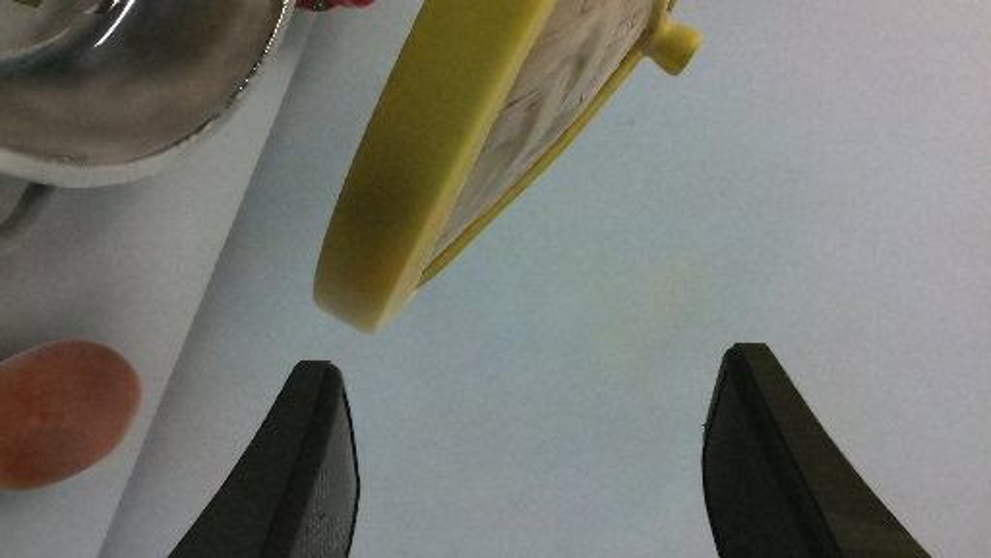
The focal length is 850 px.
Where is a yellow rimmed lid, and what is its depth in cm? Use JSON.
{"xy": [446, 103], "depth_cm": 13.9}
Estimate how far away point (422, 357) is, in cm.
49.0
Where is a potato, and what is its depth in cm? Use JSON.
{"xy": [53, 382], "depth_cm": 36.9}
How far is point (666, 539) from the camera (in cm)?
42.8
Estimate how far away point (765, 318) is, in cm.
45.4
